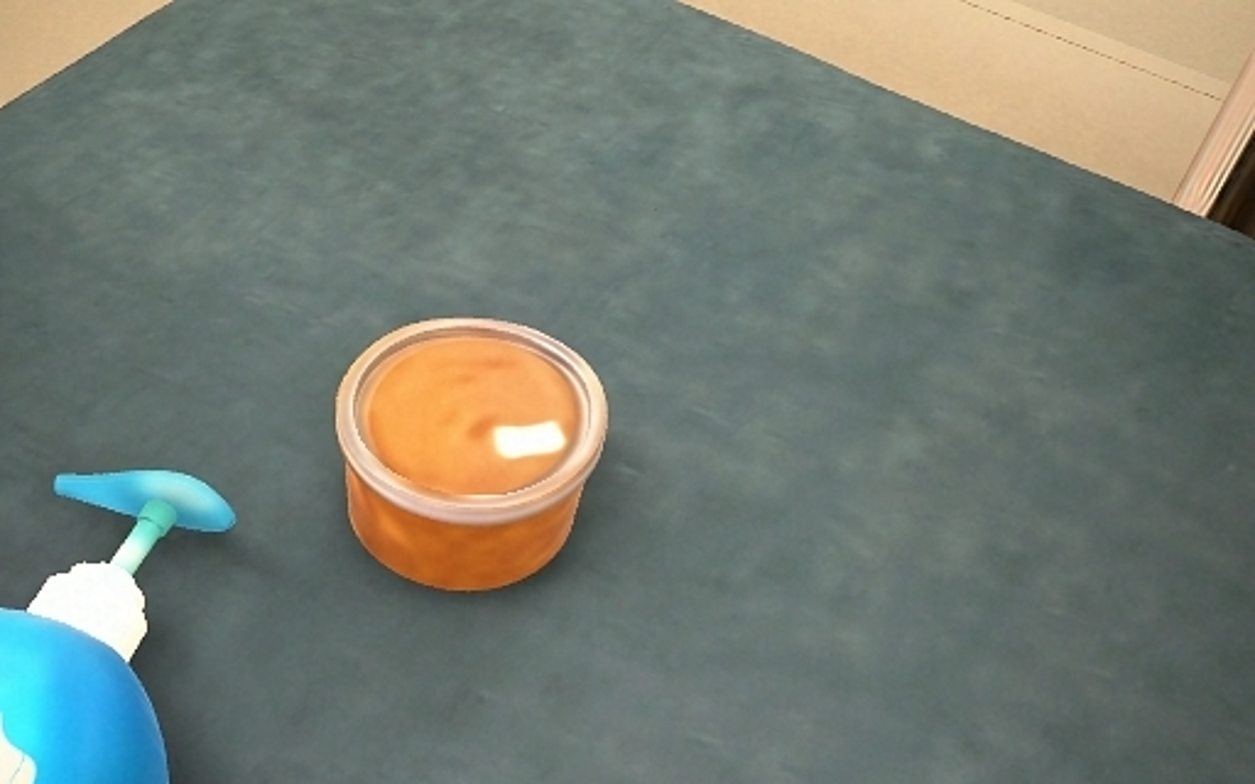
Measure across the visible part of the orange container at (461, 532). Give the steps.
True size ≈ 7.8 cm
Edges: (350, 522), (563, 542)
Size in pixels = √((563 - 350)² + (542 - 522)²) = 214 px
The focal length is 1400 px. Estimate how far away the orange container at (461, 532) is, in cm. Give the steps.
Distance from the camera = focal length · true size / size in pixels = 1400 · 7.8 / 214 = 51.0 cm
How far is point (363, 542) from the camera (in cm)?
51.2
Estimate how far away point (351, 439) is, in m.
0.47
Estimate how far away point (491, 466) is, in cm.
47.8
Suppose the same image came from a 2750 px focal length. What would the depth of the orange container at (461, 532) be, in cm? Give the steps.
Distance from the camera = focal length · true size / size in pixels = 2750 · 7.8 / 214 = 100.2 cm
